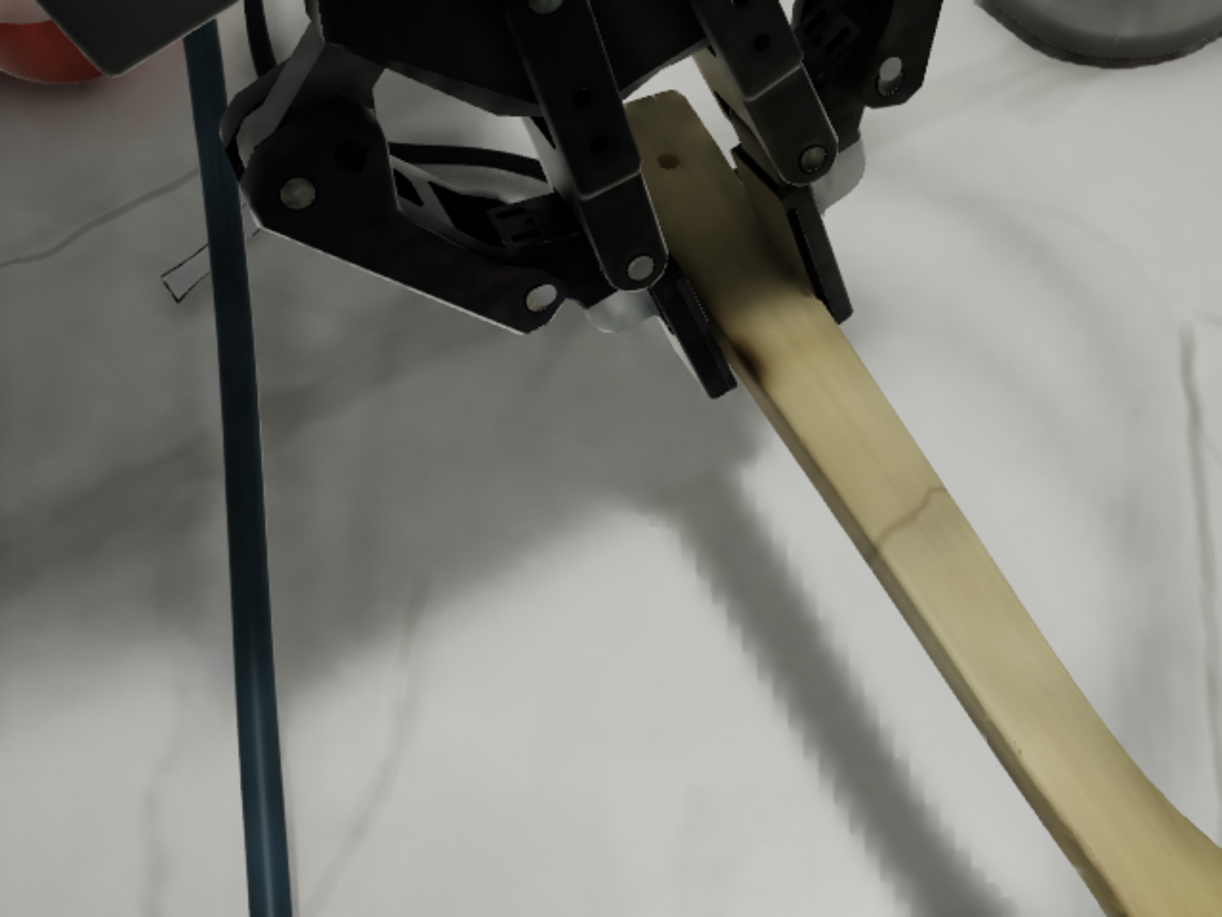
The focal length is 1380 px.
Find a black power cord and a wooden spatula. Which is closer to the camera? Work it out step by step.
Black power cord: at (428, 153), depth ≈ 40.5 cm
Wooden spatula: at (1047, 711), depth ≈ 22.5 cm
Compare the depths: 22.5 < 40.5
Answer: wooden spatula
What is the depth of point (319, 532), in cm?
36.5
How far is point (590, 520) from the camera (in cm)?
35.7
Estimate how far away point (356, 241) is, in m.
0.22
